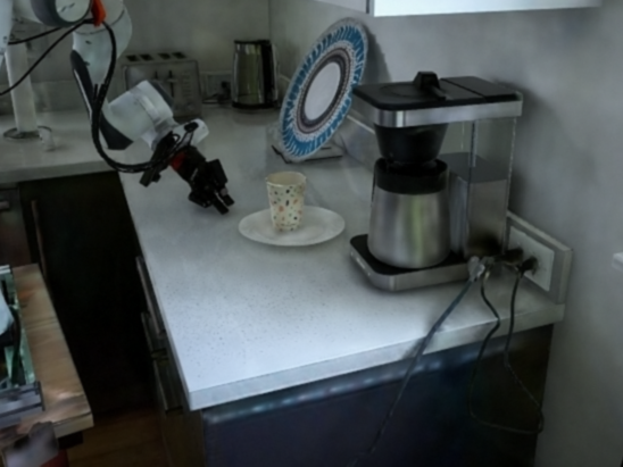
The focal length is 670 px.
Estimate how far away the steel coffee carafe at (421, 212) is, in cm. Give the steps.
True size ≈ 14.2 cm
Edge pixels: (370, 211), (450, 214)
Size in pixels = √((450 − 370)² + (214 − 211)²) = 80 px
Depth = focal length × true size / size in pixels = 670 × 14.2 / 80 = 118.9 cm
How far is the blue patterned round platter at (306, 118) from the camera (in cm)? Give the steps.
True size ≈ 43.1 cm
Edge pixels: (293, 162), (352, 17)
Size in pixels = √((352 − 293)² + (162 − 17)²) = 157 px
Depth = focal length × true size / size in pixels = 670 × 43.1 / 157 = 183.9 cm
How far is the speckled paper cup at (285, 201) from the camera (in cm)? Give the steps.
True size ≈ 13.3 cm
Edge pixels: (285, 171), (285, 231)
Size in pixels = 231 − 171 = 60 px
Depth = focal length × true size / size in pixels = 670 × 13.3 / 60 = 148.5 cm
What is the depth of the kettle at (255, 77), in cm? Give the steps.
True size ≈ 25.1 cm
Edge pixels: (255, 36), (255, 109)
Size in pixels = 109 − 36 = 73 px
Depth = focal length × true size / size in pixels = 670 × 25.1 / 73 = 230.4 cm
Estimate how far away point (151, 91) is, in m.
1.446
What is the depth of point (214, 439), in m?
1.001
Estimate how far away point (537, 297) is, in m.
1.176
